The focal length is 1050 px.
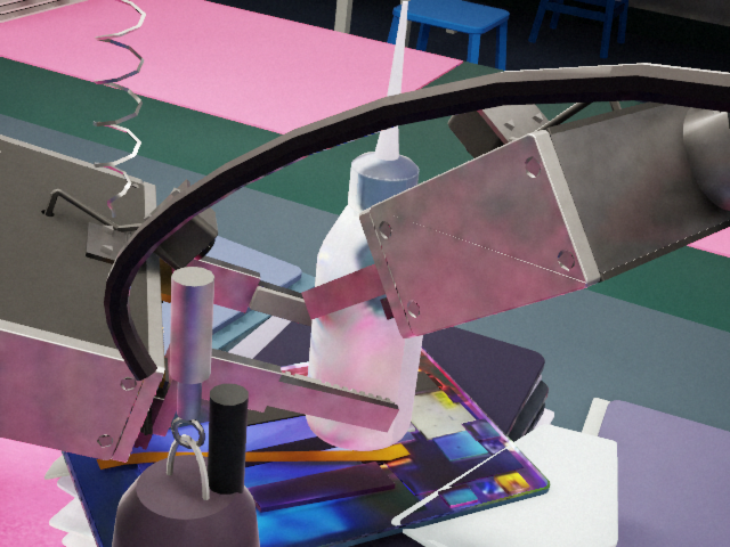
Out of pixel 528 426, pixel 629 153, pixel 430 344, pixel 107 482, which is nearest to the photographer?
pixel 629 153

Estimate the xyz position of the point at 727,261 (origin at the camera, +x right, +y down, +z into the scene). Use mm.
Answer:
(371, -12, 1075)

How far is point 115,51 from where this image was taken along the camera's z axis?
147.5 cm

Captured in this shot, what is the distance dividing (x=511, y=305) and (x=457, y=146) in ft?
3.337

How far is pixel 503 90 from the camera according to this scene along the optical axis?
0.150 meters

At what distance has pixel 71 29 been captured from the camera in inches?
61.06

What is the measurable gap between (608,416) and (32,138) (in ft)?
2.365

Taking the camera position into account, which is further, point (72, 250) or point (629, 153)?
point (72, 250)

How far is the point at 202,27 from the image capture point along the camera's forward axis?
163.0cm

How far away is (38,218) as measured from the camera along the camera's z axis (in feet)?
1.378

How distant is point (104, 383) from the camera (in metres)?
0.360

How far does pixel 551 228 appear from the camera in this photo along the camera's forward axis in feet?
0.897

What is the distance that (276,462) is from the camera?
57.6 centimetres

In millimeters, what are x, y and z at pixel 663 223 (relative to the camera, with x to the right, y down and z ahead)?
(84, -14, 295)

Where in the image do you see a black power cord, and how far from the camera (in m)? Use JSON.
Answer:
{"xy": [430, 101], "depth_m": 0.158}

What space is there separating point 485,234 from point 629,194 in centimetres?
4.1

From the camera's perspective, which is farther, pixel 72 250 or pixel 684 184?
pixel 72 250

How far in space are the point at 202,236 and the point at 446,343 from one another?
1.092 ft

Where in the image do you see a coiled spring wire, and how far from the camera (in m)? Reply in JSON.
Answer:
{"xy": [103, 38], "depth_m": 0.195}
